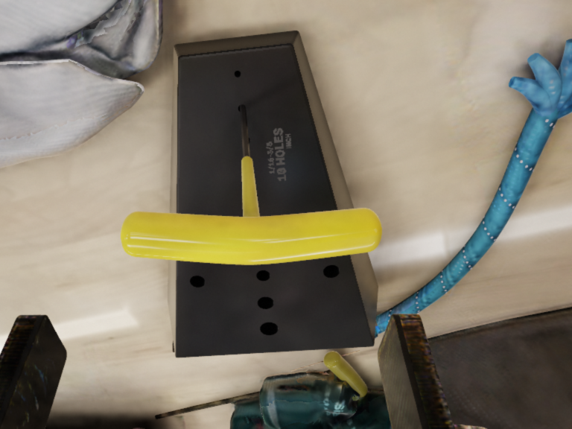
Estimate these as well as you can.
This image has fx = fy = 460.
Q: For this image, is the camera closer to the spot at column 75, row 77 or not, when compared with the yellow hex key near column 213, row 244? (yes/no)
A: no
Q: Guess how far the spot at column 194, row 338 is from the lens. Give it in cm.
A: 29.0 cm
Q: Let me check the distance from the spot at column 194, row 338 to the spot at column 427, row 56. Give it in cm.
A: 20.9 cm
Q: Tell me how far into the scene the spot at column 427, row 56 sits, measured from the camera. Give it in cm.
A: 21.8 cm
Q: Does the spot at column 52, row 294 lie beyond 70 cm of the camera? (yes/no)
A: no
